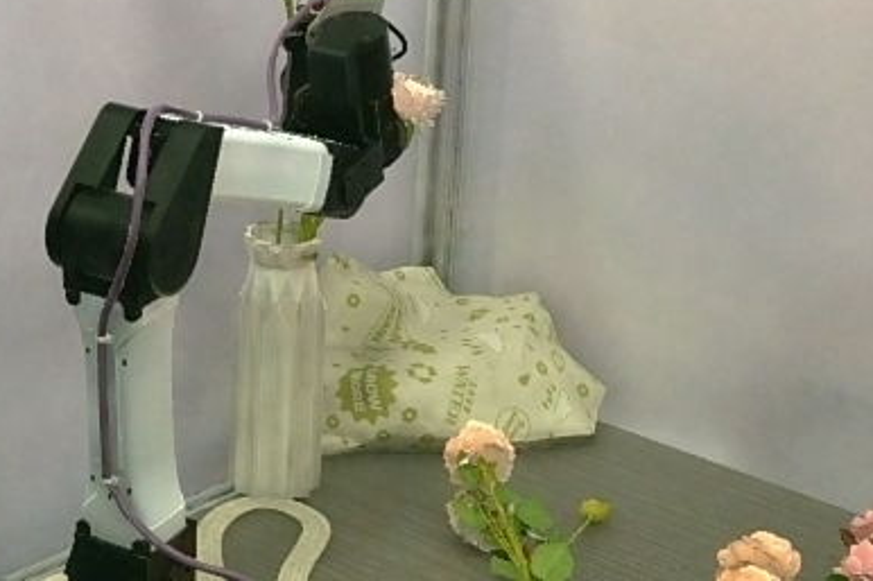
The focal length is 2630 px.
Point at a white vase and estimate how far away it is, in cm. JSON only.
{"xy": [286, 340], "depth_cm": 230.7}
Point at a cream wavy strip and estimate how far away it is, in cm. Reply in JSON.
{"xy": [204, 536], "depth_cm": 226.3}
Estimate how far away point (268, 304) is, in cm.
230.5
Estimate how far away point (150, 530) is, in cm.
187.9
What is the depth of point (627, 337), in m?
2.542
